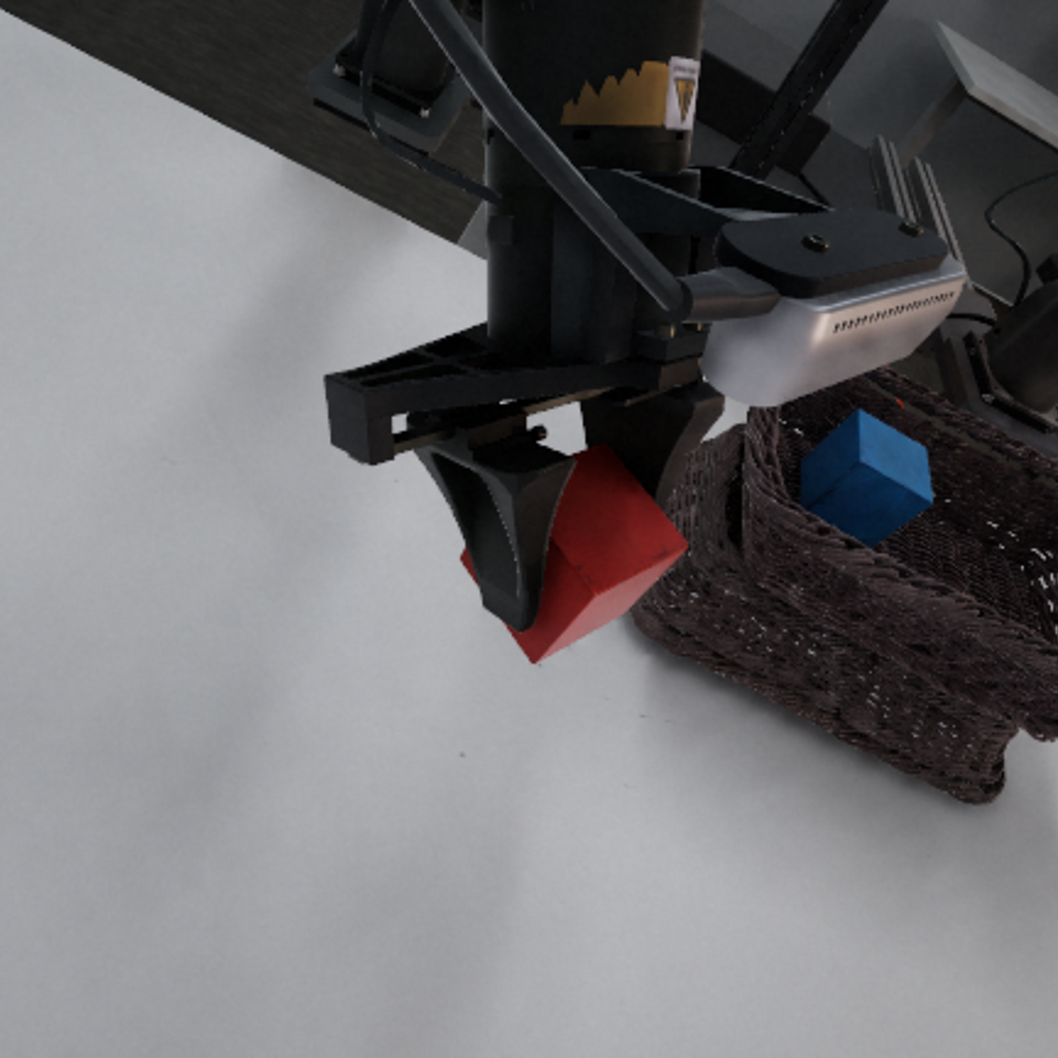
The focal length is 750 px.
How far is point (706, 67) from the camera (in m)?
0.895
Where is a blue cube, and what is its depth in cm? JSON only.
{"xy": [892, 473], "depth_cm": 41.0}
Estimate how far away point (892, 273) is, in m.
0.167
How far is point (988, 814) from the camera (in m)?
0.492
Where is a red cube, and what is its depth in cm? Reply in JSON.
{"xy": [608, 530], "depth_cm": 24.8}
